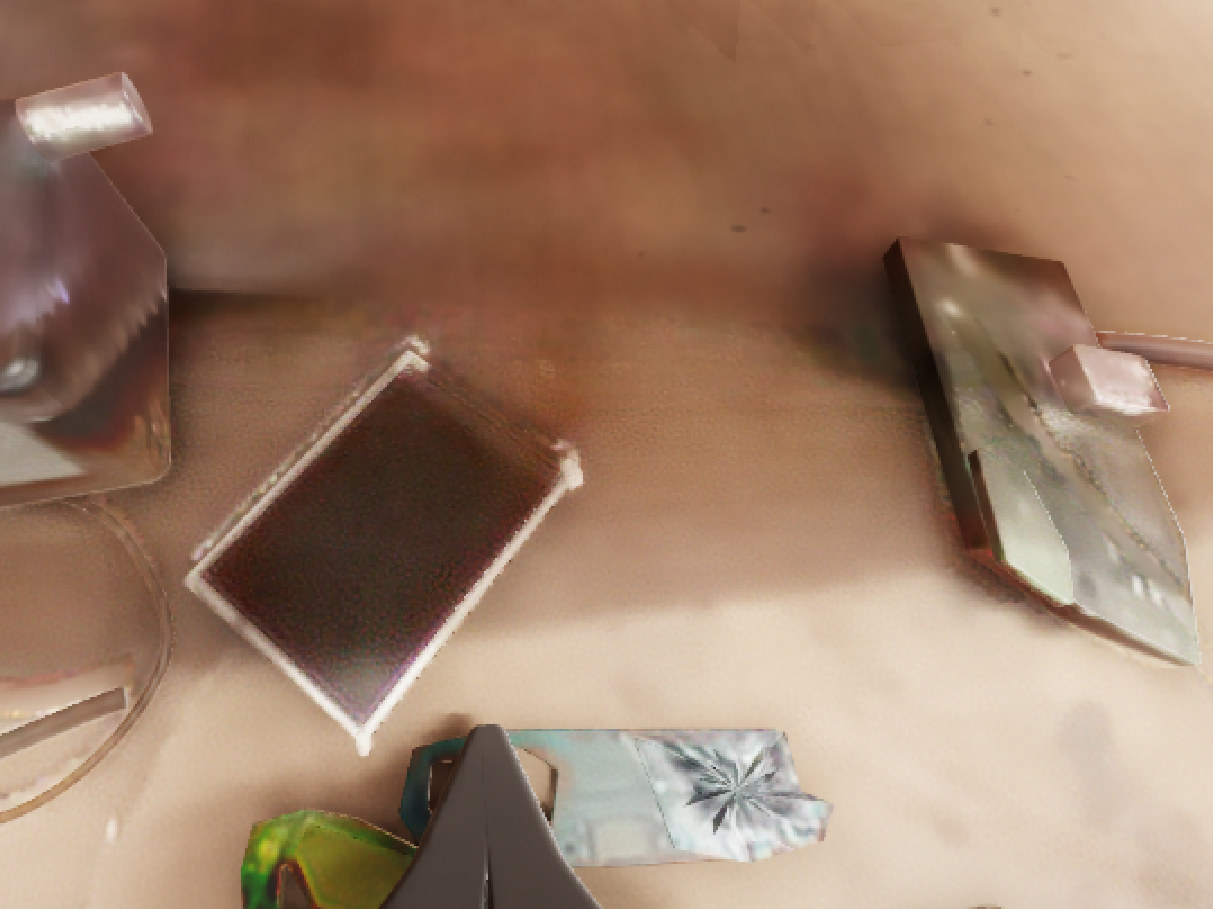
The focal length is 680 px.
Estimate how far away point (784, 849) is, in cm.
9.9
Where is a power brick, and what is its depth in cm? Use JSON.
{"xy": [3, 264], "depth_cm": 9.6}
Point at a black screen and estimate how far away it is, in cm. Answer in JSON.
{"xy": [343, 590], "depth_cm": 11.5}
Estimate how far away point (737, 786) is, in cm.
10.3
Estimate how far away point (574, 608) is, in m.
0.118
